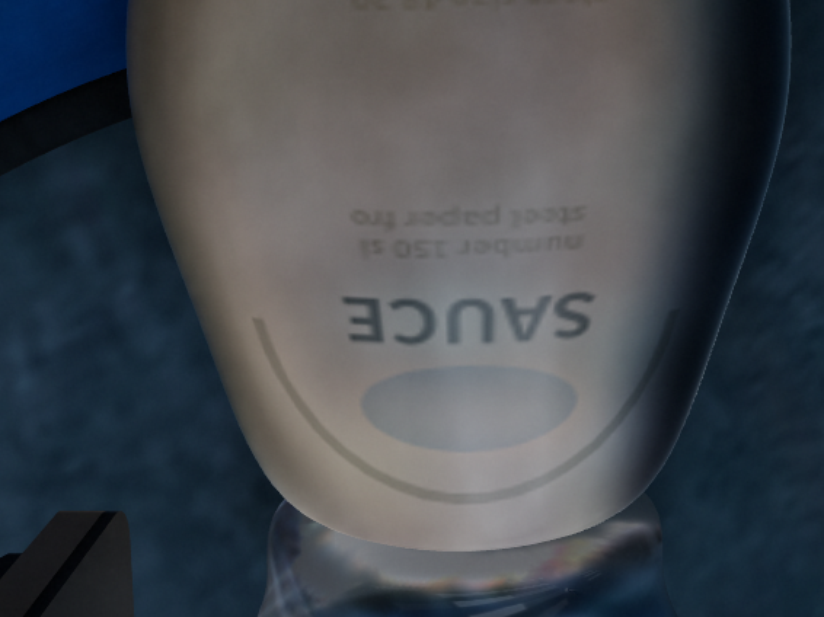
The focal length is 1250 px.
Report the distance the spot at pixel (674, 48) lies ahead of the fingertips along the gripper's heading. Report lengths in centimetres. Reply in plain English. The approach-axis offset between the TCP and the spot at pixel (674, 48) is 2.2 centimetres.
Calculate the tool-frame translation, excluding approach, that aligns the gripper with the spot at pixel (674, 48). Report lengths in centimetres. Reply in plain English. The in-plane displacement from the gripper axis to the spot at pixel (674, 48) amounts to 2.3 centimetres to the right and 6.1 centimetres up.
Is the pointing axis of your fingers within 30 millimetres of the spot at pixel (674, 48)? No
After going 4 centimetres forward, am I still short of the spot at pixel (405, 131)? No
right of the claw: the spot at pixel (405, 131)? No
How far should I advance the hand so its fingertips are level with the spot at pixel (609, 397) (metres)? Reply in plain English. The gripper's remaining advance to be level with the spot at pixel (609, 397) is 0.030 metres.
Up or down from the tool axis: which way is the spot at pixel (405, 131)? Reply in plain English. In the gripper's frame, the vertical direction toward the spot at pixel (405, 131) is up.
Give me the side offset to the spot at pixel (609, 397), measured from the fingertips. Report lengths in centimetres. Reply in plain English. With respect to the gripper tips, the lateral displacement of the spot at pixel (609, 397) is 1.6 centimetres to the right.
